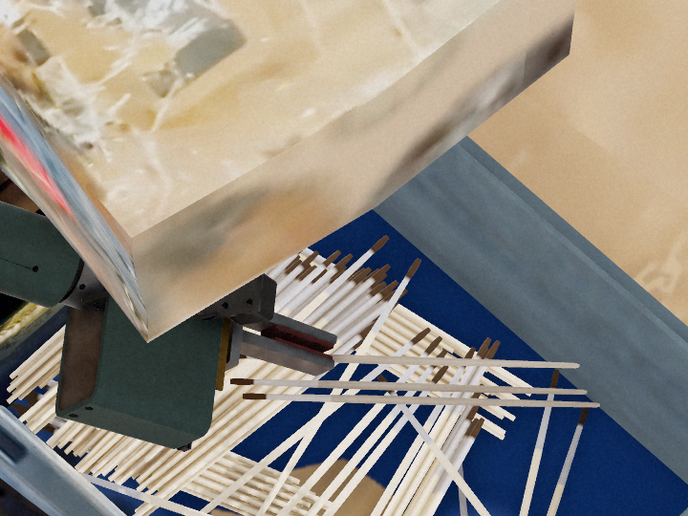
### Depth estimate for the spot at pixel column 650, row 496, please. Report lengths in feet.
7.3 feet.

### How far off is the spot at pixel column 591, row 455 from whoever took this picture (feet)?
7.3 feet.

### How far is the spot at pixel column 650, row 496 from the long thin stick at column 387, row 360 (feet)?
0.6 feet.

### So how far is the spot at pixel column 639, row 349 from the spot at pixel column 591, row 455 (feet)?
0.3 feet.

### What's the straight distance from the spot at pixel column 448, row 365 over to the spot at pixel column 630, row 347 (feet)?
0.3 feet.

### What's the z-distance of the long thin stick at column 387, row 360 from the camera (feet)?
7.1 feet.

